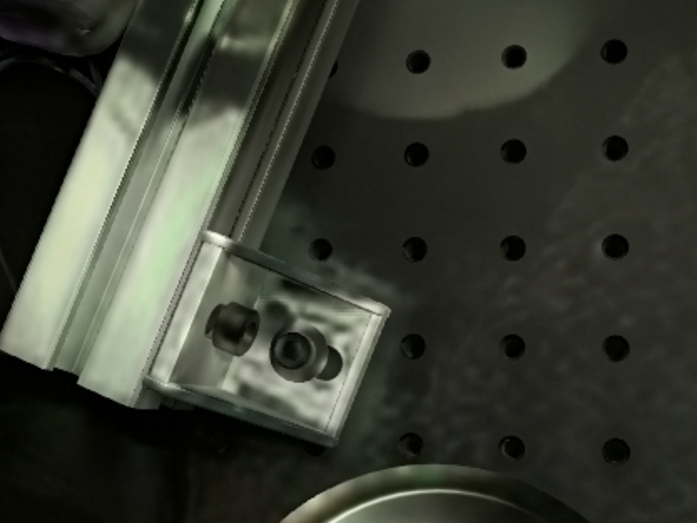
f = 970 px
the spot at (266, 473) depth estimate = 25.4 cm
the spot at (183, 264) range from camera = 22.6 cm
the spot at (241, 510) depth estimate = 25.4 cm
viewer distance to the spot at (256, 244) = 25.9 cm
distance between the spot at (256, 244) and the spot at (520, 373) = 7.7 cm
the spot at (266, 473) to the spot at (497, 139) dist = 10.6 cm
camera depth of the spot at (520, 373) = 24.4 cm
